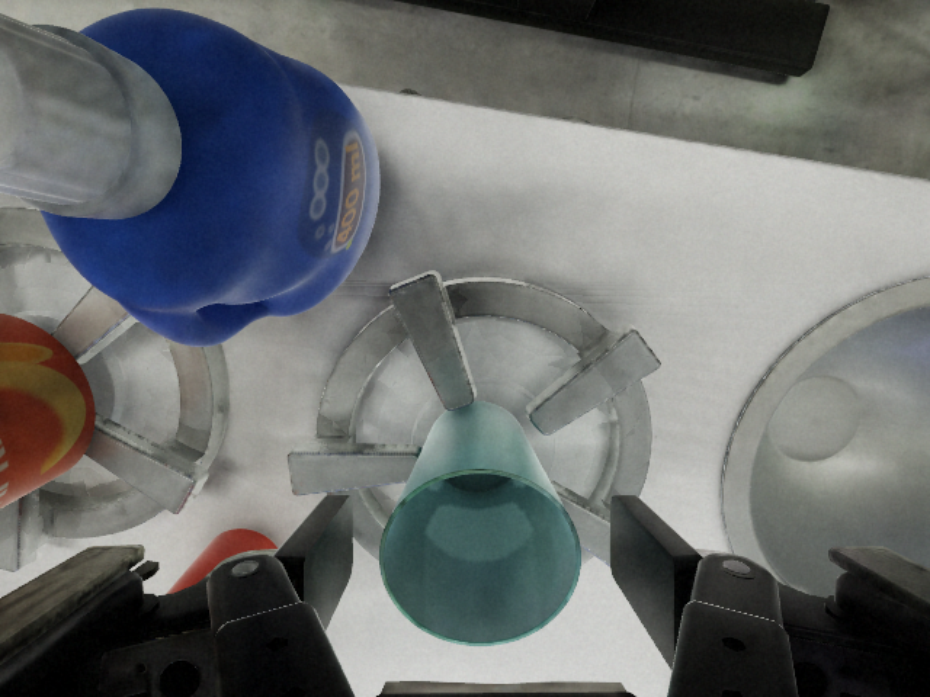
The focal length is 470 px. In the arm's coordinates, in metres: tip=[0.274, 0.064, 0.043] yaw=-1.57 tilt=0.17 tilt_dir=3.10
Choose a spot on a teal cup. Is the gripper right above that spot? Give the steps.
Teal cup: pixel (457, 530)
Where the gripper would land: (475, 450)
Error right in the picture ≈ -0.007 m
Error up in the picture ≈ -0.019 m
Picture right, in the arm's axes = (cos(yaw), sin(yaw)) = (cos(-1.57), sin(-1.57)) = (0.001, -1.000)
Picture up, in the arm's axes = (-sin(yaw), cos(yaw)) = (1.000, 0.001)
Move = error right × picture right + error up × picture up = -0.007 × (0.001, -1.000) + (-0.019) × (1.000, 0.001) = (-0.019, 0.007) m
Target = tip + move = (0.274, 0.064) + (-0.019, 0.007) = (0.255, 0.071) m
Distance to move = √((-0.019)² + 0.007²) = 0.02025 m
Lined up (within 0.02 m)? 0.02025 ≥ 0.02, so no
